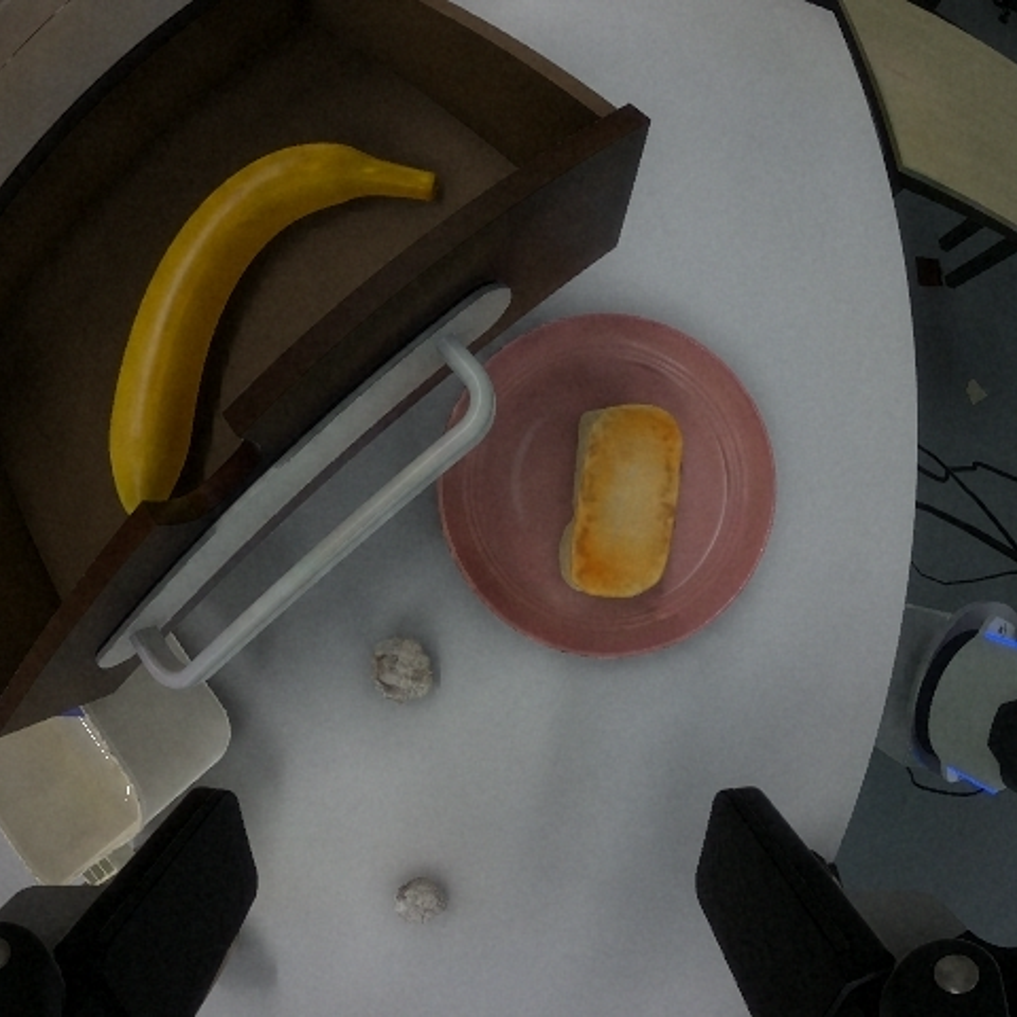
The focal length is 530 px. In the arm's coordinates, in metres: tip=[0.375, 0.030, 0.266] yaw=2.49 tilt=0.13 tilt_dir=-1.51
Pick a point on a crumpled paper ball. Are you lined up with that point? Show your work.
Crumpled paper ball: pixel (429, 897)
Spot straight below the gripper: (520, 600)
Gap right in the picture ~ -0.061 m
Gap up in the picture ~ -0.217 m
Picture right, in the arm's axes = (cos(yaw), sin(yaw)) = (cos(2.49), sin(2.49)) = (-0.795, 0.606)
Picture up, in the arm's axes = (-sin(yaw), cos(yaw)) = (-0.606, -0.795)
Move = gap right * picture right + gap up * picture up = -0.061 * (-0.795, 0.606) + (-0.217) * (-0.606, -0.795) = (0.180, 0.136) m
Target = tip + move = (0.375, 0.030) + (0.180, 0.136) = (0.555, 0.166) m
Length of the move = sqrt(0.180**2 + 0.136**2) = 0.226 m
Lined up (within 0.02 m)? 0.226 >= 0.02, so no
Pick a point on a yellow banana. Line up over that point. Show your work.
Yellow banana: pixel (172, 337)
Spot straight below the gripper: (520, 600)
Gap right in the picture ~ -0.130 m
Gap up in the picture ~ 0.118 m
Picture right, in the arm's axes = (cos(yaw), sin(yaw)) = (cos(2.49), sin(2.49)) = (-0.795, 0.606)
Picture up, in the arm's axes = (-sin(yaw), cos(yaw)) = (-0.606, -0.795)
Move = gap right * picture right + gap up * picture up = -0.130 * (-0.795, 0.606) + 0.118 * (-0.606, -0.795) = (0.032, -0.173) m
Target = tip + move = (0.375, 0.030) + (0.032, -0.173) = (0.407, -0.143) m
Length of the move = sqrt(0.032**2 + (-0.173)**2) = 0.176 m
Lined up already (within 0.02 m)? 0.176 >= 0.02, so no
